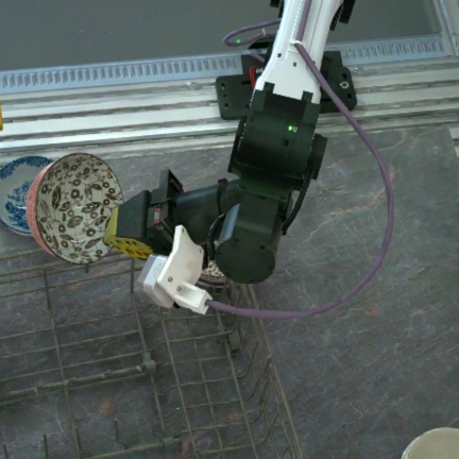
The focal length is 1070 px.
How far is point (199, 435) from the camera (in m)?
1.342
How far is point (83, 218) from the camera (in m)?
1.168
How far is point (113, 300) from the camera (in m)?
1.417
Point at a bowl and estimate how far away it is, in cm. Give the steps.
Location: (63, 204)
Edges: (62, 260), (85, 153)
Apparent size = sqrt((85 - 62)^2 + (260 - 153)^2) = 109 px
Physical size ≈ 11.4 cm
Depth = focal length * physical size / apparent size = 1070 * 11.4 / 109 = 111.9 cm
